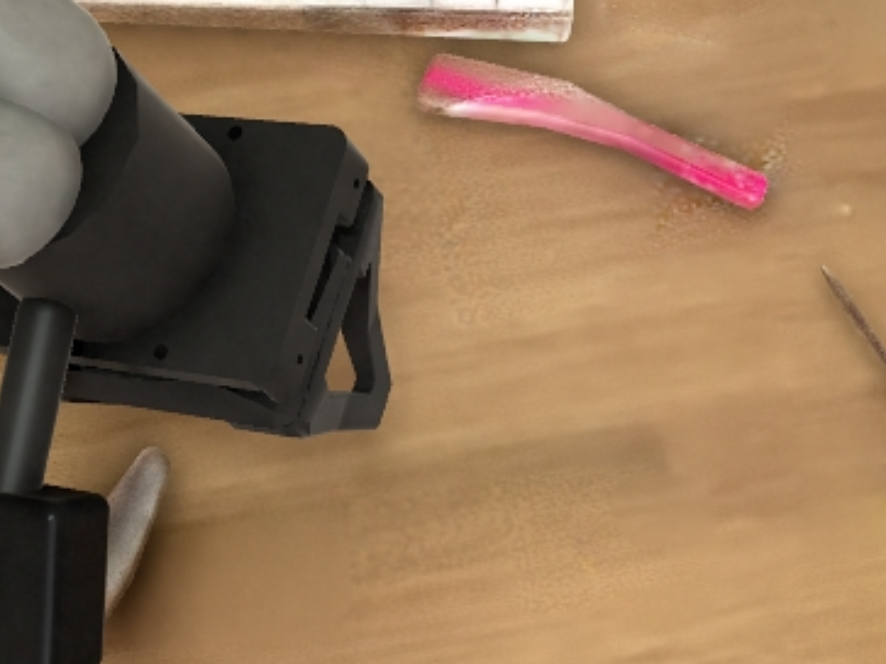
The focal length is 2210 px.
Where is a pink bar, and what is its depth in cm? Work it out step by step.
Position in the image: (528, 103)
Edges: (425, 75), (763, 177)
Apparent span = sqrt((763 - 425)**2 + (177 - 75)**2) = 353 px
Physical span ~ 12.9 cm
Depth = focal length * physical span / apparent span = 2210 * 12.9 / 353 = 80.8 cm
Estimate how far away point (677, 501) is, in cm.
75.4
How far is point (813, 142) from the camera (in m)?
0.814
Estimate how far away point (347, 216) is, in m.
0.514
